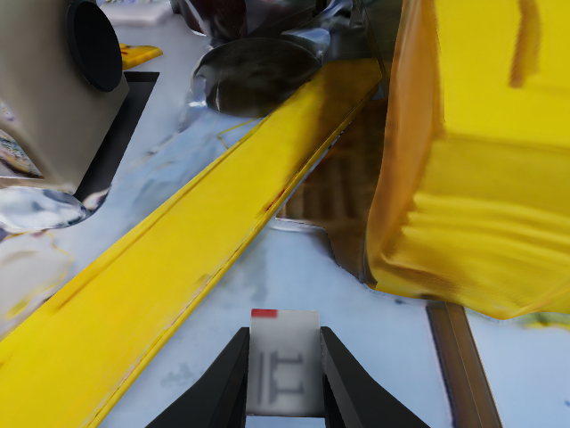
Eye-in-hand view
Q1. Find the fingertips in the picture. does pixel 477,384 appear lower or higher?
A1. lower

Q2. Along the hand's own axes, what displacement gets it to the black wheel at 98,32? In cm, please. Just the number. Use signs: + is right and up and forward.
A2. -13.8, 12.6, 17.4

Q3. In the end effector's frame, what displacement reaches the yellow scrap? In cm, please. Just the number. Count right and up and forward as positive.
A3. -16.4, 12.2, 27.7

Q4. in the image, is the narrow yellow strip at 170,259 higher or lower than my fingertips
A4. higher

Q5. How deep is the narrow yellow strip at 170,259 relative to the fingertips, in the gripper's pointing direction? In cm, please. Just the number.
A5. 7.9

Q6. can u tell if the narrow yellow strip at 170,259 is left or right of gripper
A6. left

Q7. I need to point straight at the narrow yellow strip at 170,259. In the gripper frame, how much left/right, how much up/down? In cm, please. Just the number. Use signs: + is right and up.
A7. -7.0, -1.3

